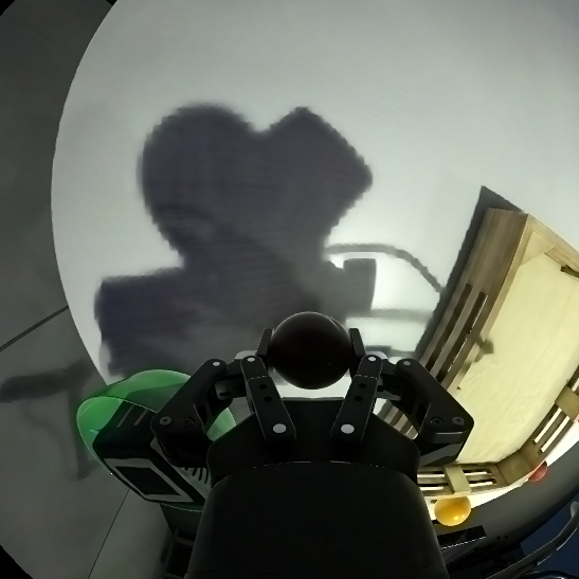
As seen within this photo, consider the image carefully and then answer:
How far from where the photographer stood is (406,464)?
0.267ft

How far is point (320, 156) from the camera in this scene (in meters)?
0.179

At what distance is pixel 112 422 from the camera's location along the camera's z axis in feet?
0.608

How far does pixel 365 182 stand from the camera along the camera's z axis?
0.600ft

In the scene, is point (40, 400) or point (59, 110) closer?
point (59, 110)

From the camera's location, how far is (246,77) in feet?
0.530

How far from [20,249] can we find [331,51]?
0.821 metres

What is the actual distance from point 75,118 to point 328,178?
24.2 centimetres

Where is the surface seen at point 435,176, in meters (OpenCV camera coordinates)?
(0.108, -0.084, 0.177)

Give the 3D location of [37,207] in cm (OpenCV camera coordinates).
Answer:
(-69.2, -21.1, 52.2)

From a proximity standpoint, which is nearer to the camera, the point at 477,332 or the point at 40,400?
the point at 477,332

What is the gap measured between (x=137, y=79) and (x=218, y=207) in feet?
0.458

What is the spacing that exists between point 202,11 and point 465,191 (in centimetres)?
26.3

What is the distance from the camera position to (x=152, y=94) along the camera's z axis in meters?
0.166

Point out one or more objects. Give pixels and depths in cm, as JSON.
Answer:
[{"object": "dark purple fruit", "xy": [326, 349], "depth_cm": 15.6}, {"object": "wooden box", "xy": [501, 325], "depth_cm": 20.7}]

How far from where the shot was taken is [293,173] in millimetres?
184

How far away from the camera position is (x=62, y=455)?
674mm

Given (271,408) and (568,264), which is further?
(568,264)
